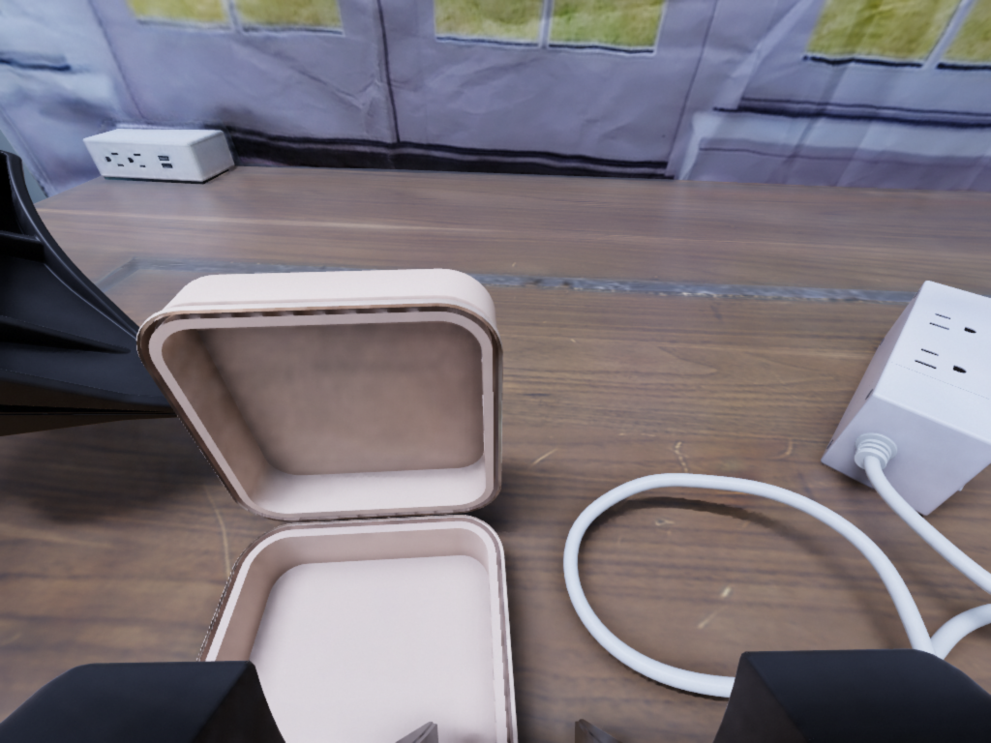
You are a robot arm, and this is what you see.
In the gripper's camera frame, the direction toward the light pink box at <318, 422> is up.
Relative to the jaws, the side-to-side position of the white power strip cord at <714, 683> is 2.7in to the right.
The side-to-side move that centers the gripper on the light pink box at <318, 422> is 2.7in to the left.
Centering the claw on the point at <164, 354> means moving it 3.7in to the left and 4.3in up.
Straight-line range from the fingertips to the point at <904, 547>: 7.5in.
